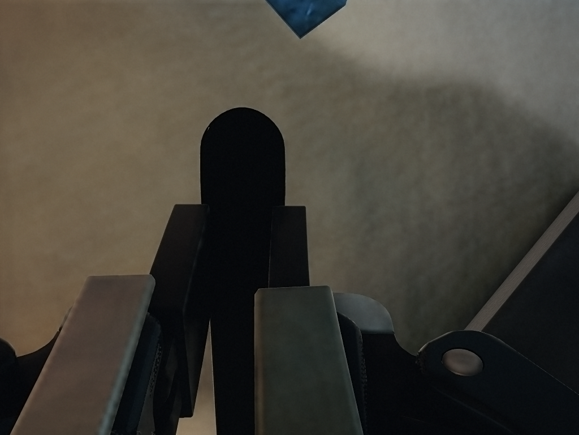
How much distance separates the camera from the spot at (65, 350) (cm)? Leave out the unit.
7.1
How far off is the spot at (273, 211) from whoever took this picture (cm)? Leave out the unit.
12.3
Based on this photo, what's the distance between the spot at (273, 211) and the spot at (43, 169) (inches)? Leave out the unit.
4.6
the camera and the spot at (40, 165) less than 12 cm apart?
no
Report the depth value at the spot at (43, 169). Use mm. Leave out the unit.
208
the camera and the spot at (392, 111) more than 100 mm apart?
yes
